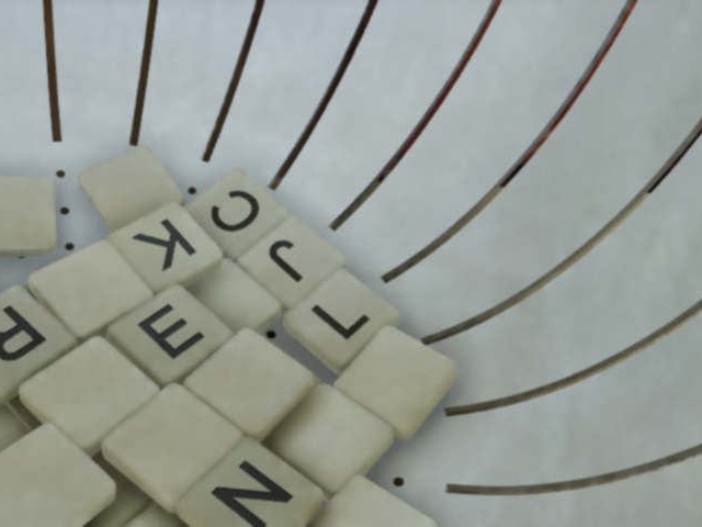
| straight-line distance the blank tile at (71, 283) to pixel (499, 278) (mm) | 90 |
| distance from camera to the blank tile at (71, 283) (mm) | 157 |
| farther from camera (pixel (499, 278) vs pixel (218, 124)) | pixel (218, 124) |
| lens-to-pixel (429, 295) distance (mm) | 174 |
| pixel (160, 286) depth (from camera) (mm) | 162 |
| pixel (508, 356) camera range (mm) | 160 |
